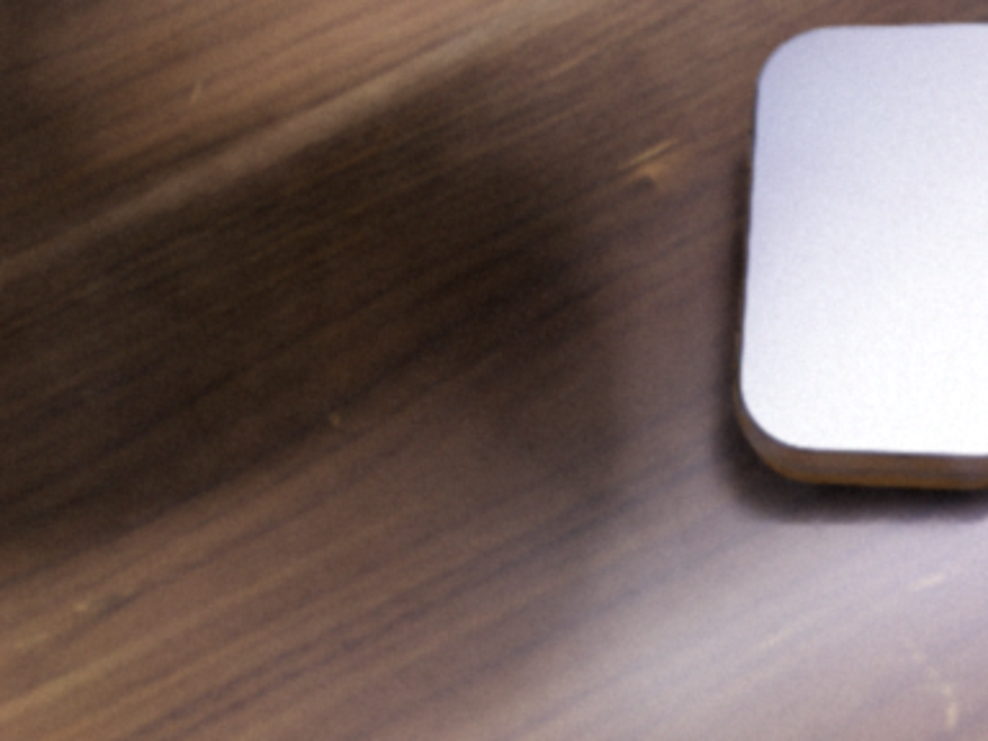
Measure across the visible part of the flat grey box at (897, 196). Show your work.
Physical size ≈ 9.7 cm
Opposite edges: (897, 26), (897, 485)
Size in the image = 485 - 26 = 459 px
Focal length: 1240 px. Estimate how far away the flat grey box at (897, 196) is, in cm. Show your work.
Distance from the camera = focal length * physical size / size in the image = 1240 * 9.7 / 459 = 26.2 cm
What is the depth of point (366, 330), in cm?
28.6
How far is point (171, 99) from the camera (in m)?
0.317
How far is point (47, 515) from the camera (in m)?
0.286
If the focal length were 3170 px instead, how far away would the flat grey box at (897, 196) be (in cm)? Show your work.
Distance from the camera = focal length * physical size / size in the image = 3170 * 9.7 / 459 = 67.0 cm
